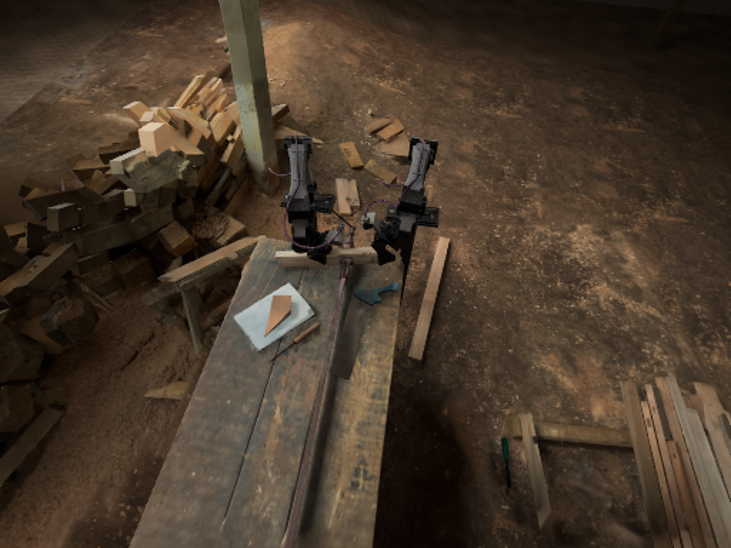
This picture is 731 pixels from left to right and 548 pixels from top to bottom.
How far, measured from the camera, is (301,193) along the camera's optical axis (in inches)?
51.46

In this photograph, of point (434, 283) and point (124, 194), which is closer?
point (124, 194)

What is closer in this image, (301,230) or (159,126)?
(301,230)

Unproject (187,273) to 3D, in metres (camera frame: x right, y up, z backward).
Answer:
(-0.752, 0.003, -1.705)

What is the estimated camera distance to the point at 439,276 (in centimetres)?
256.9

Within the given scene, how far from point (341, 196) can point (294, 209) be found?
5.119 ft

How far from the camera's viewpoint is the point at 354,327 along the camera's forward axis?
1.406 metres

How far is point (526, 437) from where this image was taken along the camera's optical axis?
6.304ft

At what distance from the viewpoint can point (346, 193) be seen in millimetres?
2844

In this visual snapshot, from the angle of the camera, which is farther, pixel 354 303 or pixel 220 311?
pixel 220 311

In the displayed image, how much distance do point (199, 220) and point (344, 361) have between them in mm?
1141

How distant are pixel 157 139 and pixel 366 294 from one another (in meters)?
0.942

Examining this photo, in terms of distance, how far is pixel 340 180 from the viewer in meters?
2.911

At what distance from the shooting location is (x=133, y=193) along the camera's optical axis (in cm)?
156.5

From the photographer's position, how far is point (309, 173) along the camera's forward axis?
154.0 centimetres

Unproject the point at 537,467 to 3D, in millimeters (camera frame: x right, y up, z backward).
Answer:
(782, -879, -1832)

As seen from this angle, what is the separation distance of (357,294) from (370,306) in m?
0.064
